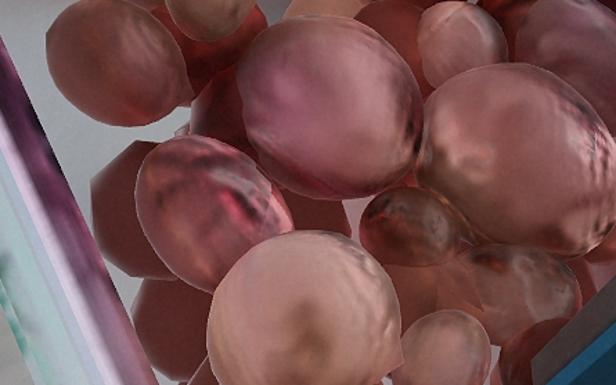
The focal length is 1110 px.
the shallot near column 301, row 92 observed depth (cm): 24.1
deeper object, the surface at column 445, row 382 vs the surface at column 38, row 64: surface at column 38, row 64
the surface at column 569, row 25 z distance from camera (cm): 29.2
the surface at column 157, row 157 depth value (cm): 22.8
